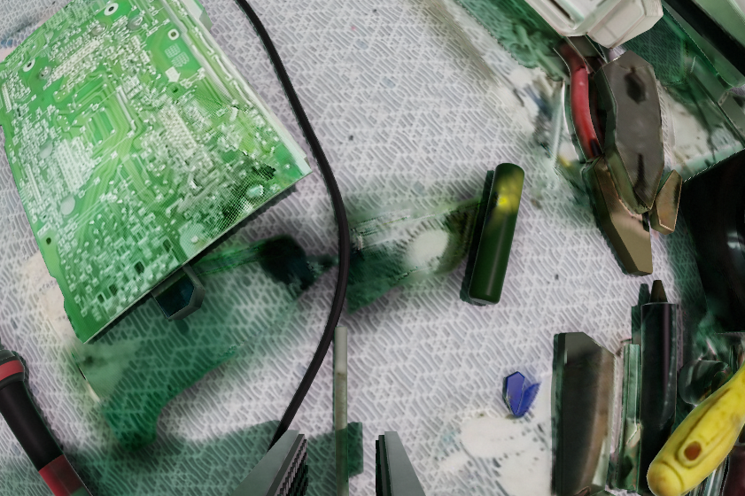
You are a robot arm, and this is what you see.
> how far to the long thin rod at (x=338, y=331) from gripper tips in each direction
left 3 mm, up 44 mm, forward 32 mm
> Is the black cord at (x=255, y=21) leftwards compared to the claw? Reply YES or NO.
YES
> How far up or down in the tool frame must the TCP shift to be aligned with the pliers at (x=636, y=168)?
up 118 mm
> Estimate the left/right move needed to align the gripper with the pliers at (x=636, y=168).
right 135 mm
